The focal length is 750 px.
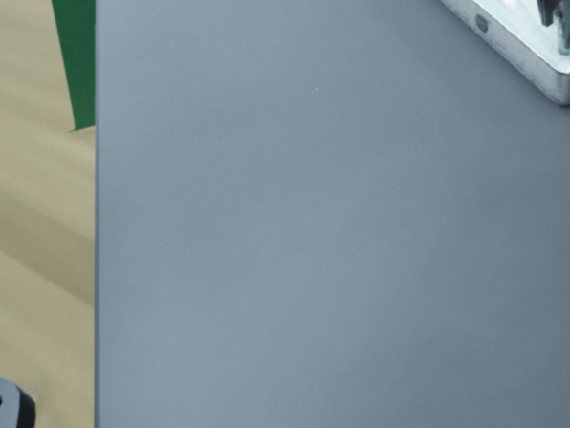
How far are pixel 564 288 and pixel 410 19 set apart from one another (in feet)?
0.561

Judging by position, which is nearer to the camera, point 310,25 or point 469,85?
point 469,85

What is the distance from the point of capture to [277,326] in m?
0.303

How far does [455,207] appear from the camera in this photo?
31.3 centimetres

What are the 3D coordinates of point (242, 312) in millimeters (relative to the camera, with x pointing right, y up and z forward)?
(-18, -41, 311)

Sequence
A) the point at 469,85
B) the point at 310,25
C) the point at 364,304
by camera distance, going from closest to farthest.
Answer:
the point at 364,304
the point at 469,85
the point at 310,25

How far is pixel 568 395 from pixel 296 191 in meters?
0.143

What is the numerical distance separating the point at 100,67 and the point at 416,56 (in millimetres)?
181

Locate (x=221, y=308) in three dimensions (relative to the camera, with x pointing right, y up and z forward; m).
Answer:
(-0.027, -0.039, 0.314)

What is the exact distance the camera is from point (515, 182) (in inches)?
12.30

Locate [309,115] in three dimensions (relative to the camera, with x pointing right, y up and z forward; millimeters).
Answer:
(12, 48, 365)

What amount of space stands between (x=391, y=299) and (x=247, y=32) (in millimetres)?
189

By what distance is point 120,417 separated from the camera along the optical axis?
0.297 metres

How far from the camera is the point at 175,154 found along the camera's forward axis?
37.3 centimetres

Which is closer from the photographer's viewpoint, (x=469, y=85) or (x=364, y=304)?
(x=364, y=304)

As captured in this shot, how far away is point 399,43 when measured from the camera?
1.238ft

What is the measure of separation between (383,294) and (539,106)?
11.4 centimetres

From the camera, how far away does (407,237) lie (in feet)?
1.019

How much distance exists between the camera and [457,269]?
29.6 centimetres

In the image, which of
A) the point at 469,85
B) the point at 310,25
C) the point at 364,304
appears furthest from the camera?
the point at 310,25

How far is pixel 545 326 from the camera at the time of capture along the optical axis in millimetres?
274
